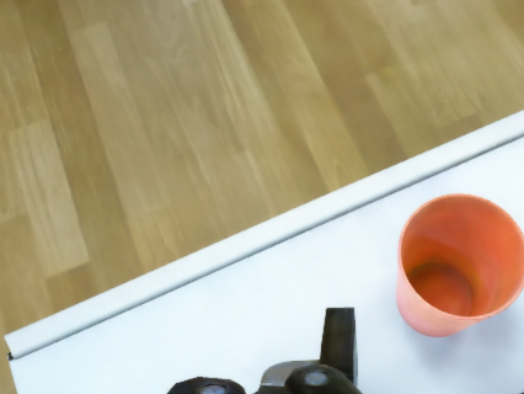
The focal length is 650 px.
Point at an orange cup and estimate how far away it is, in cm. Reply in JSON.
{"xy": [456, 282], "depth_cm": 24.9}
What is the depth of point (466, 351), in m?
0.242
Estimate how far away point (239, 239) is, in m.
0.257
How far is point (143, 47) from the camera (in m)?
0.435
